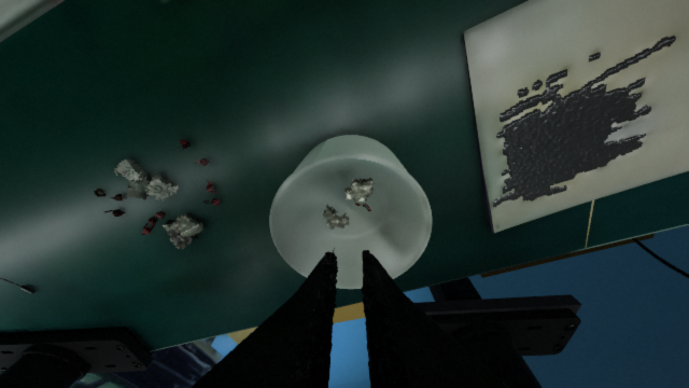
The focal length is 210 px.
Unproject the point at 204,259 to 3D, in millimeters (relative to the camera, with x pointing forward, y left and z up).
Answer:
(207, 140, -65)

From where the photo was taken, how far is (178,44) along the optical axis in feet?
0.422

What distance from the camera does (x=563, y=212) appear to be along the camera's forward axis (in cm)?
17.9

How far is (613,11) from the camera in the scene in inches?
4.64

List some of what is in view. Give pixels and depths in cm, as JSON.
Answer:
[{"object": "crumpled scraps", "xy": [363, 185], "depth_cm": 12.6}]

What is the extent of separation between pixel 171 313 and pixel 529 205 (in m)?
0.386

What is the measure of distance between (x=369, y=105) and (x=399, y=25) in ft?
0.151

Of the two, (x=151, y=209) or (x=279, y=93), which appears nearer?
(x=279, y=93)

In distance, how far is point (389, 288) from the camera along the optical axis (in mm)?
62

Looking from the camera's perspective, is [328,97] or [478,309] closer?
[328,97]

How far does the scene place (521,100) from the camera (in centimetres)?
13.8

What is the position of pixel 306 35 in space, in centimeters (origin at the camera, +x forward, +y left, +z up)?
(12.6, 2.3, 9.6)

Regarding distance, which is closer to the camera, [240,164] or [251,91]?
[251,91]

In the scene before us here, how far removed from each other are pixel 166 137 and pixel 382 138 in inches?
6.28

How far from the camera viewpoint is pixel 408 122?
0.147 m

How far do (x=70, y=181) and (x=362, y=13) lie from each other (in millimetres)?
258

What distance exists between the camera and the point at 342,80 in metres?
0.136

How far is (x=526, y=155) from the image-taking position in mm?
153
